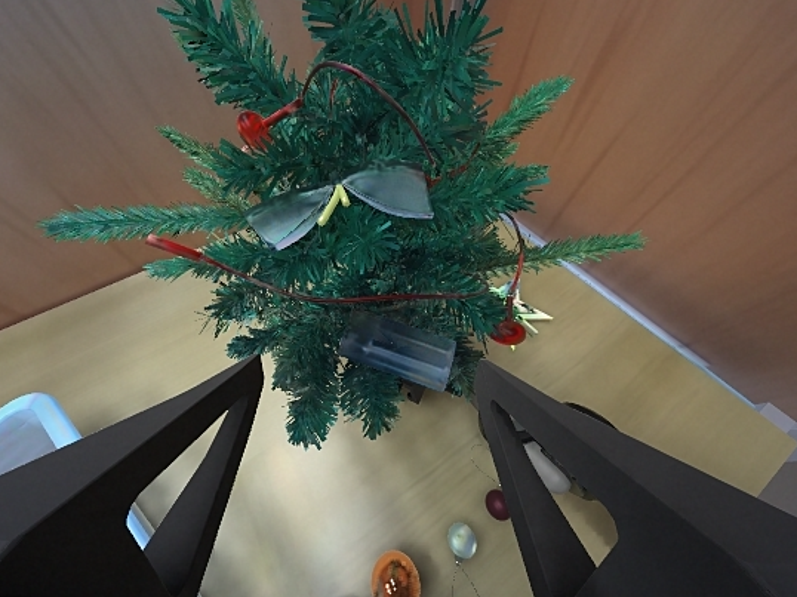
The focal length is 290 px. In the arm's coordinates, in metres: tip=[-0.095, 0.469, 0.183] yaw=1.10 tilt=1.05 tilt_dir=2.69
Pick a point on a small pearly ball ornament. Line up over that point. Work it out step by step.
Small pearly ball ornament: at (462, 542)
Going straight down, the gripper lands at: (370, 418)
Error right in the image ≈ 0.093 m
Error up in the image ≈ -0.085 m
Image right, in the arm's axes = (cos(yaw), sin(yaw)) = (cos(1.10), sin(1.10)) = (0.454, 0.891)
Image up, in the arm's axes = (-sin(yaw), cos(yaw)) = (-0.891, 0.454)
Move = error right * image right + error up * image up = 0.093 * (0.454, 0.891) + (-0.085) * (-0.891, 0.454) = (0.118, 0.044) m
Goal = tip + move = (-0.095, 0.469) + (0.118, 0.044) = (0.023, 0.513) m
Length of the move = sqrt(0.118^2 + 0.044^2) = 0.126 m
Lined up before moving (within 0.02 m)? 0.126 >= 0.02, so no
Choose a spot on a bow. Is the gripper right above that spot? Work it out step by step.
Bow: at (268, 219)
Going straight down, the gripper lands at: (370, 418)
Error right in the image ≈ -0.048 m
Error up in the image ≈ 0.064 m
Image right, in the arm's axes = (cos(yaw), sin(yaw)) = (cos(1.10), sin(1.10)) = (0.454, 0.891)
Image up, in the arm's axes = (-sin(yaw), cos(yaw)) = (-0.891, 0.454)
Move = error right * image right + error up * image up = -0.048 * (0.454, 0.891) + 0.064 * (-0.891, 0.454) = (-0.079, -0.014) m
Goal = tip + move = (-0.095, 0.469) + (-0.079, -0.014) = (-0.174, 0.455) m
Length of the move = sqrt((-0.079)^2 + (-0.014)^2) = 0.080 m
Lined up (within 0.02 m)? 0.080 >= 0.02, so no
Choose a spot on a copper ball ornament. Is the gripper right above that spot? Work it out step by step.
Copper ball ornament: at (400, 585)
Going straight down, the gripper lands at: (370, 418)
Error right in the image ≈ 0.028 m
Error up in the image ≈ -0.112 m
Image right, in the arm's axes = (cos(yaw), sin(yaw)) = (cos(1.10), sin(1.10)) = (0.454, 0.891)
Image up, in the arm's axes = (-sin(yaw), cos(yaw)) = (-0.891, 0.454)
Move = error right * image right + error up * image up = 0.028 * (0.454, 0.891) + (-0.112) * (-0.891, 0.454) = (0.113, -0.026) m
Goal = tip + move = (-0.095, 0.469) + (0.113, -0.026) = (0.018, 0.443) m
Length of the move = sqrt(0.113^2 + (-0.026)^2) = 0.116 m
Lined up (within 0.02 m)? 0.116 >= 0.02, so no
